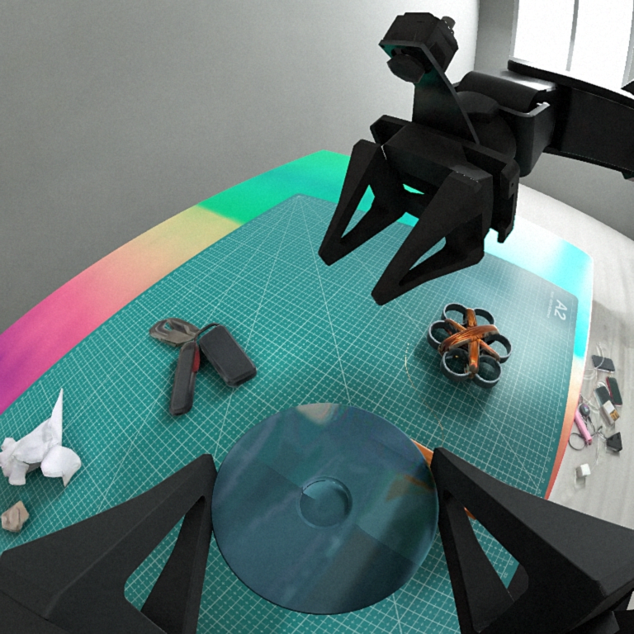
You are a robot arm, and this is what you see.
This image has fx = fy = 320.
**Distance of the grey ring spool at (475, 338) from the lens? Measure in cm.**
From the lens, the grey ring spool at (475, 338) is about 25.7 centimeters away.

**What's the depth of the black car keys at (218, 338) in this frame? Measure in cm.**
The camera sees the black car keys at (218, 338) at a depth of 28.0 centimeters.

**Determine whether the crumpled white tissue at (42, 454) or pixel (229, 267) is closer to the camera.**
Of the crumpled white tissue at (42, 454) and pixel (229, 267), the camera is closer to the crumpled white tissue at (42, 454).

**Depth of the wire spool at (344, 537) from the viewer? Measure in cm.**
The camera sees the wire spool at (344, 537) at a depth of 8.3 centimeters.

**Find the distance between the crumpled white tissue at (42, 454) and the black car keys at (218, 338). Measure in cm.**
The 3D distance between the crumpled white tissue at (42, 454) and the black car keys at (218, 338) comes to 18.8 centimeters.

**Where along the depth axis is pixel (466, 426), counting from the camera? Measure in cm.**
From the lens, pixel (466, 426) is about 22.6 centimeters away.

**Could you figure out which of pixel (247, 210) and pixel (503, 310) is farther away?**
Comparing pixel (247, 210) with pixel (503, 310), the object at greater depth is pixel (247, 210).

